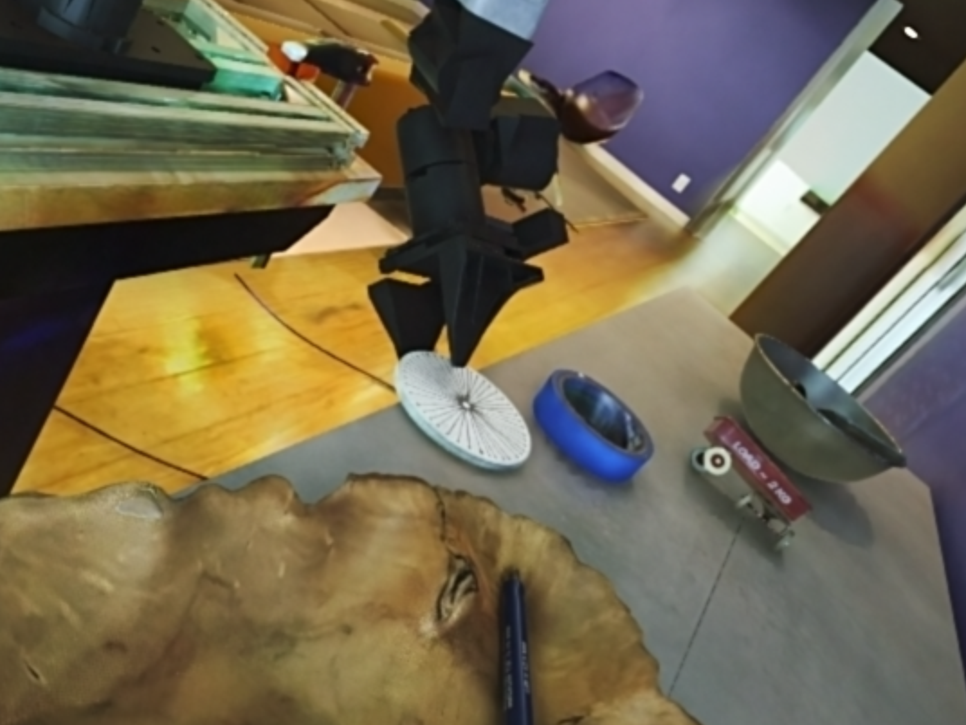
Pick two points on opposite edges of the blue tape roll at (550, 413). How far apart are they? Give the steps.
Physical size ≈ 9.1 cm
Edges: (544, 382), (638, 468)
Size in the image = √((638 − 544)² + (468 − 382)²) = 127 px
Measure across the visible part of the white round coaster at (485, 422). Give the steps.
Physical size ≈ 10.3 cm
Edges: (406, 355), (518, 467)
Size in the image = √((518 − 406)² + (467 − 355)²) = 158 px
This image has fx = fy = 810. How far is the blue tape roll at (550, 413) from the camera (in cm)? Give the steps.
Depth = focal length × physical size ÷ size in the image = 810 × 9.1 ÷ 127 = 58.0 cm
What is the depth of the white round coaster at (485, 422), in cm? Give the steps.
Depth = focal length × physical size ÷ size in the image = 810 × 10.3 ÷ 158 = 52.8 cm
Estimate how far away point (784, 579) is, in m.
0.629
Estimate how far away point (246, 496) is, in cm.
30.2
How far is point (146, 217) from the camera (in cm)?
50.6
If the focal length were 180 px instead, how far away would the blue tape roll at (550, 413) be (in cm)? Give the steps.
Depth = focal length × physical size ÷ size in the image = 180 × 9.1 ÷ 127 = 12.9 cm
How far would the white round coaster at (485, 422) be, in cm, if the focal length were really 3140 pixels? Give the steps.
Depth = focal length × physical size ÷ size in the image = 3140 × 10.3 ÷ 158 = 204.7 cm
